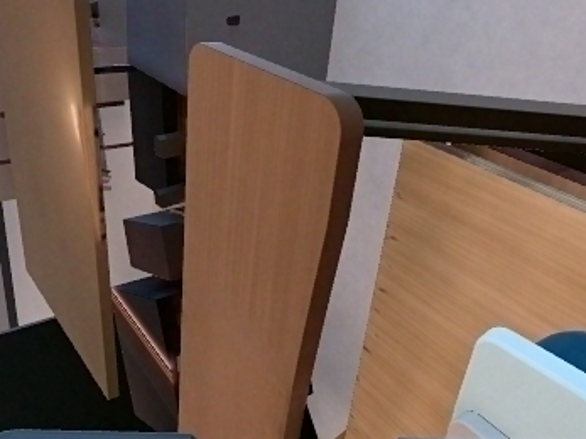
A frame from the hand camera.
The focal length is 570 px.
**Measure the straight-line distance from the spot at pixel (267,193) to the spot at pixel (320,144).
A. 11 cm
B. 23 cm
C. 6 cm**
C. 6 cm

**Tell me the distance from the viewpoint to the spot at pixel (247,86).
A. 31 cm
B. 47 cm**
A. 31 cm

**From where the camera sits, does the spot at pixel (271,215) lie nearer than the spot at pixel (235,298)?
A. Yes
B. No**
A. Yes

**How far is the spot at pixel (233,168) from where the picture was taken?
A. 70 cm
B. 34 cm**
B. 34 cm

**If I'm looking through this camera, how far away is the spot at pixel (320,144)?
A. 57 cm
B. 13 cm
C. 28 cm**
C. 28 cm

